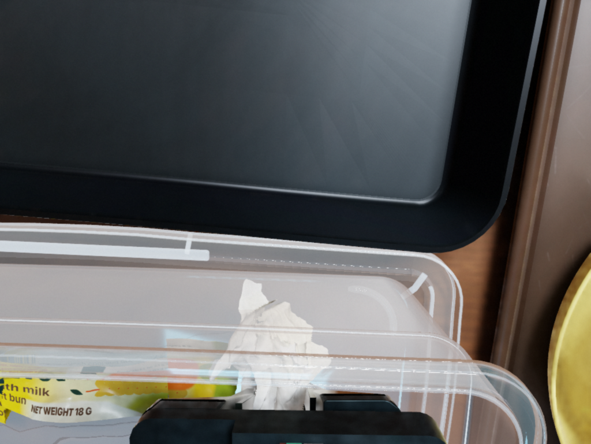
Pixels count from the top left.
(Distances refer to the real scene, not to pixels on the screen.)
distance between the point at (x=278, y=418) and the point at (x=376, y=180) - 12 centimetres
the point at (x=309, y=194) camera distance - 22 centimetres
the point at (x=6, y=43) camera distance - 20 centimetres
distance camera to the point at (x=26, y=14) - 20 centimetres
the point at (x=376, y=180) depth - 22 centimetres
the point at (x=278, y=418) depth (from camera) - 12 centimetres
